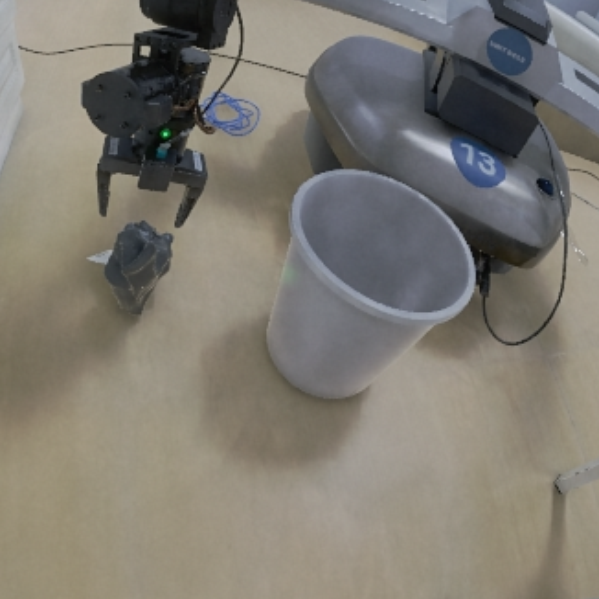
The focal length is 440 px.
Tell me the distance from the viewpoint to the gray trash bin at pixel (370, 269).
Maybe 66.0 cm.
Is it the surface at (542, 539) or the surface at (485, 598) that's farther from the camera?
The farther one is the surface at (542, 539).
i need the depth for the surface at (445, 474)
Roughly 59.3 cm from the viewpoint.
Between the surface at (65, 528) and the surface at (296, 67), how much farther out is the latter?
The surface at (296, 67) sits 89.6 cm further back.
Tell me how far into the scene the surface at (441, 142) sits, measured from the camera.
60.3 cm, roughly.
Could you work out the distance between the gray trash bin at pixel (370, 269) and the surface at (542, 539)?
Around 52.9 cm, point to point.
